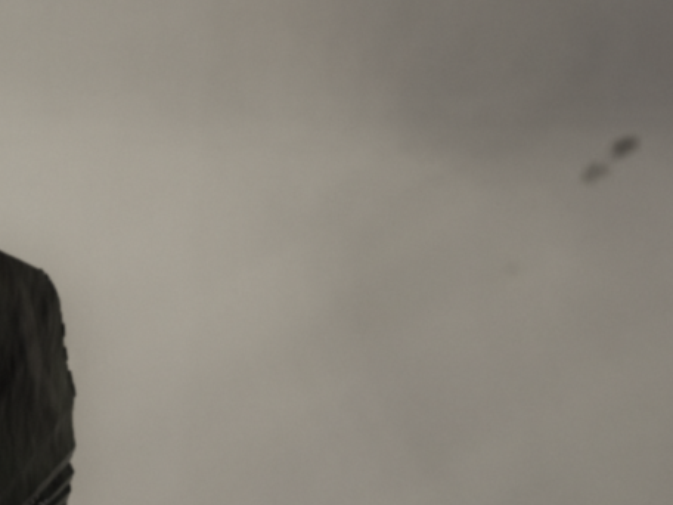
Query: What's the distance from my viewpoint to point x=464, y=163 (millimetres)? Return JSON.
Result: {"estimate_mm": 124}
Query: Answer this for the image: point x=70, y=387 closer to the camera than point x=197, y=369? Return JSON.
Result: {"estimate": true}
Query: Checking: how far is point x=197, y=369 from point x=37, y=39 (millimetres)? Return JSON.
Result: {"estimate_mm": 33}
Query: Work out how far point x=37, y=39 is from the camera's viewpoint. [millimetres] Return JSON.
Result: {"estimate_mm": 125}
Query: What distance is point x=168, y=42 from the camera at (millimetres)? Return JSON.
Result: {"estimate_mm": 123}
